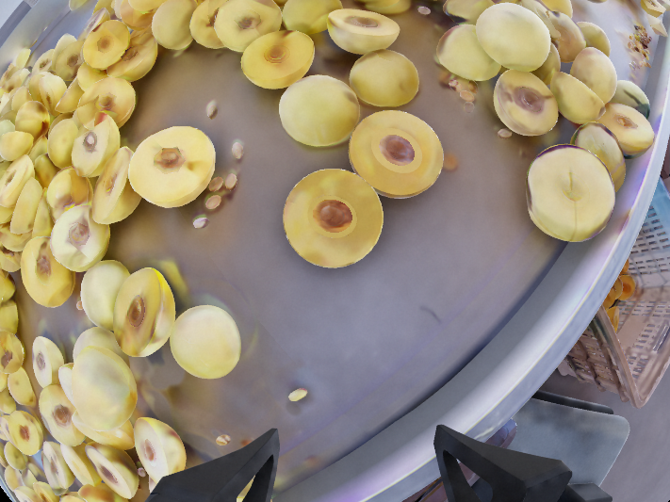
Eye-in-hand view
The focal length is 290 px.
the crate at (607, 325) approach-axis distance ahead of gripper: 16.5 centimeters.
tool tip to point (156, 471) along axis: 2.5 centimeters.
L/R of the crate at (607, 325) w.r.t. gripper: Right.
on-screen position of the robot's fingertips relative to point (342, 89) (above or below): Below.
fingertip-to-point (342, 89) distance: 22.7 centimeters.
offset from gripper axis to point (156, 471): 16.0 centimeters to the left; 9.2 centimeters down.
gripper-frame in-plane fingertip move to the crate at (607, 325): 38.7 centimeters to the right; 3.5 centimeters down.
